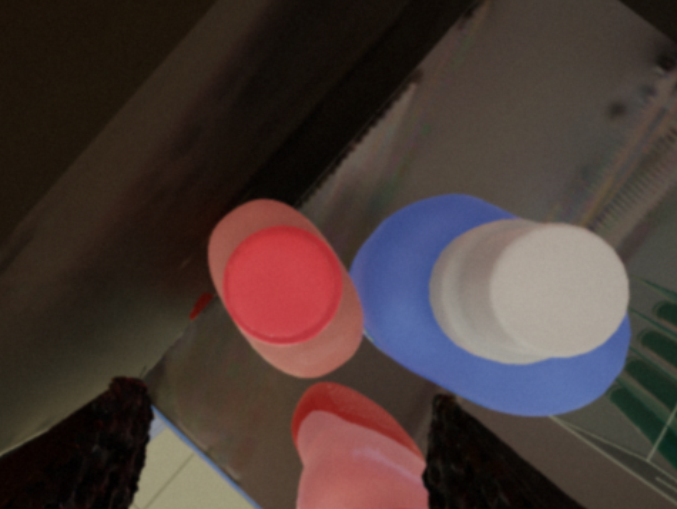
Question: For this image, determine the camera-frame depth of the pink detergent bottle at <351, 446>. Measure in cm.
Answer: 17.5 cm

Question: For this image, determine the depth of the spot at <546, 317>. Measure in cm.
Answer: 14.9 cm

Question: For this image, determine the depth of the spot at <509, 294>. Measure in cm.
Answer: 14.9 cm

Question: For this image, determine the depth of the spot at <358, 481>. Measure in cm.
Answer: 15.3 cm

